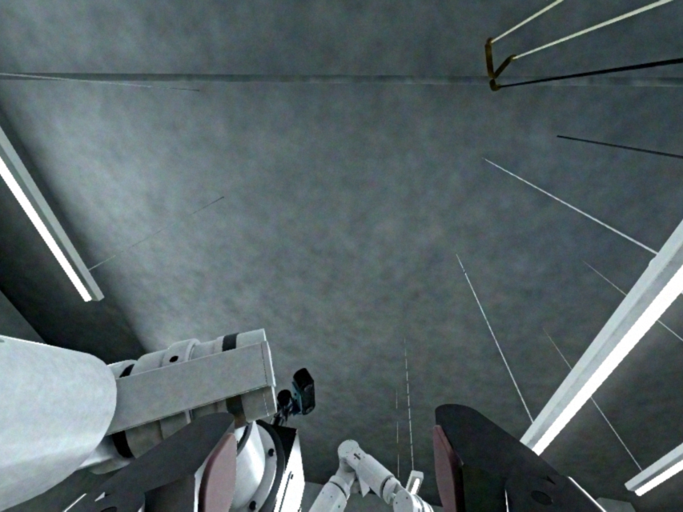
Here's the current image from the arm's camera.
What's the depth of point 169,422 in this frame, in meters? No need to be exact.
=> About 0.25 meters.
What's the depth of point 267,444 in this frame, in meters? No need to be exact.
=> About 0.45 meters.
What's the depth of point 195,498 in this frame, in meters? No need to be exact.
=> About 0.09 meters.
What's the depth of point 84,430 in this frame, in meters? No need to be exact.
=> About 0.17 meters.
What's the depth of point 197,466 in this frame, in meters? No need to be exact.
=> About 0.09 meters.
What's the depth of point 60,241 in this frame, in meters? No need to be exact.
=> About 1.29 meters.
